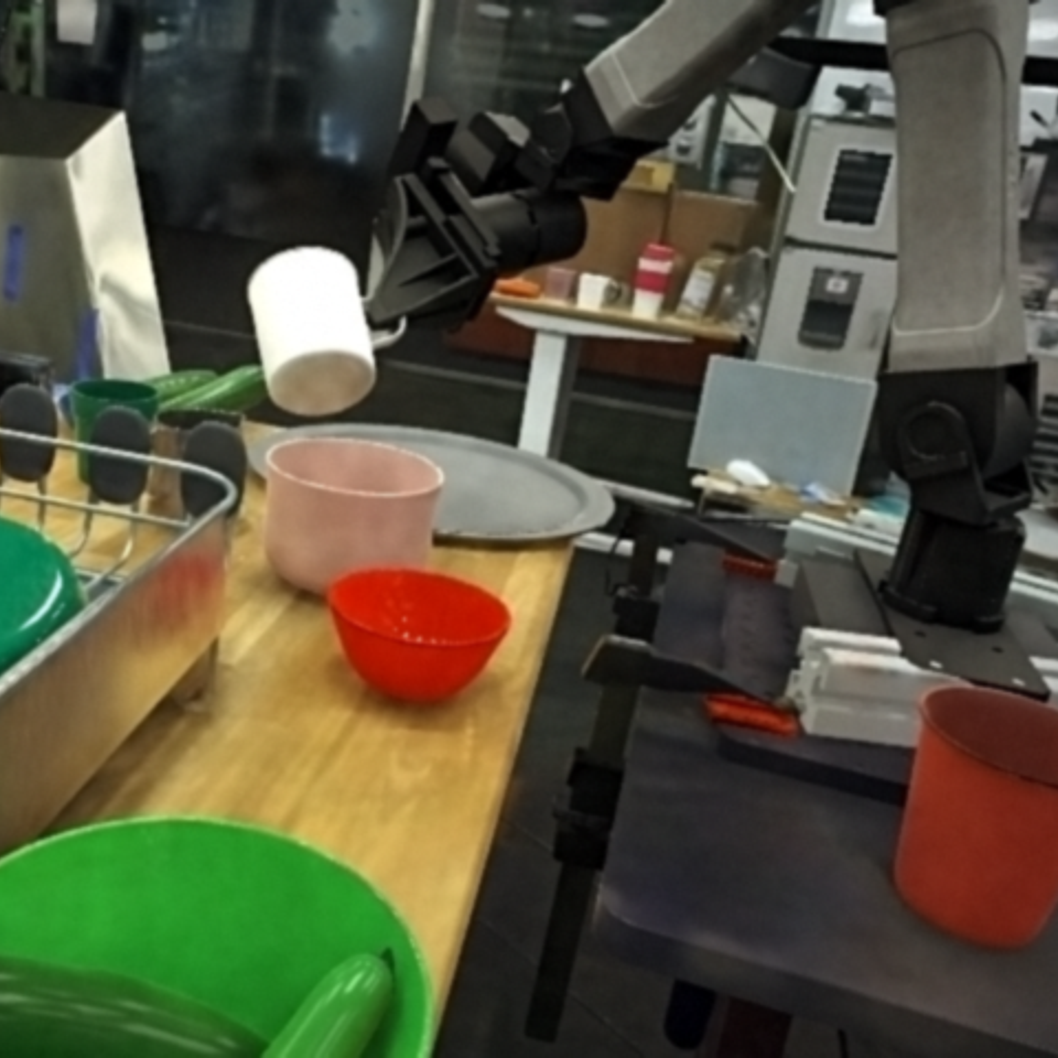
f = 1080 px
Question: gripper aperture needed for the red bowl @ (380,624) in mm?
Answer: Roughly 95 millimetres

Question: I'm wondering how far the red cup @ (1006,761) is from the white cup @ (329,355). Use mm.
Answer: Roughly 406 millimetres

